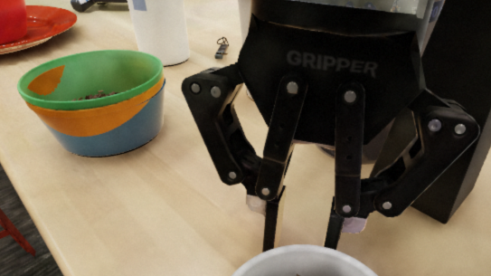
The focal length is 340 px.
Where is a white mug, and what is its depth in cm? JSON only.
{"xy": [159, 32], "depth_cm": 45.6}
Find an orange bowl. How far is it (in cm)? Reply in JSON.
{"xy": [64, 125], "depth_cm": 28.1}
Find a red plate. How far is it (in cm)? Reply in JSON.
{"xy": [40, 28], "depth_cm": 59.5}
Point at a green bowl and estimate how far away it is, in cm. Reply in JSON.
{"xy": [110, 70], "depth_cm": 36.5}
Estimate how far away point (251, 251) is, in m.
0.235
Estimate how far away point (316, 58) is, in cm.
14.5
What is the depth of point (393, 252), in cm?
23.6
